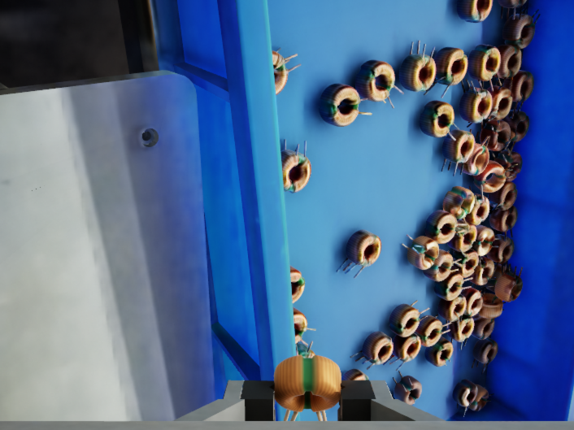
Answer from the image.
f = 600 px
the copper coil @ (304,376) distance from viewpoint = 7.0 inches.
range to point (291,171) = 12.6 inches.
measured distance point (355,388) to the copper coil @ (304,376) = 0.6 inches.
closest to lens, point (311,404) or point (448,71) = Point (311,404).
point (223,304) ↔ point (345,200) distance = 3.8 inches.
lens-to-point (345,200) distance = 14.0 inches.
closer one (point (223,304), point (355,388)) = Point (355,388).
point (335,97) camera distance = 12.2 inches.
